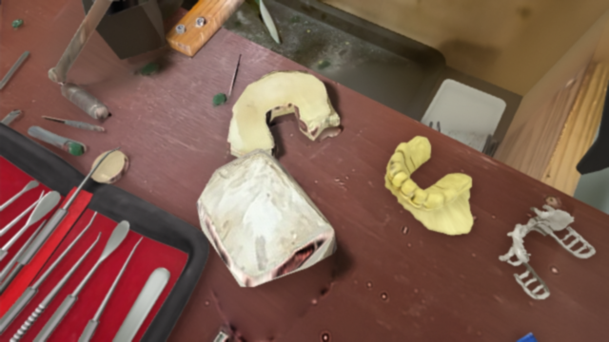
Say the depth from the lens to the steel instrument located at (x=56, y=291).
Its depth is about 161 mm.

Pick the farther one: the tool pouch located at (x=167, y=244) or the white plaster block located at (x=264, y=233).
The tool pouch is more distant.

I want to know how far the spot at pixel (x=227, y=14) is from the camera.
I'd estimate 245 mm.

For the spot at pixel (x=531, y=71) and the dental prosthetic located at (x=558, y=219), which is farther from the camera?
The spot at pixel (x=531, y=71) lies farther out.

